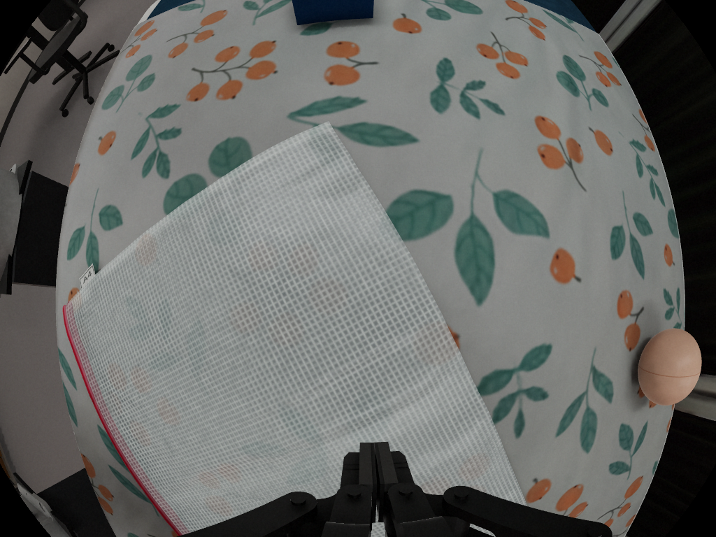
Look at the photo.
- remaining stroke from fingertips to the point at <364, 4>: 0.011 m
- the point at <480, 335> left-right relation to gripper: Right
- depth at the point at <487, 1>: 0.175 m
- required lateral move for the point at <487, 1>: Right
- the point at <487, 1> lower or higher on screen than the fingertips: Higher
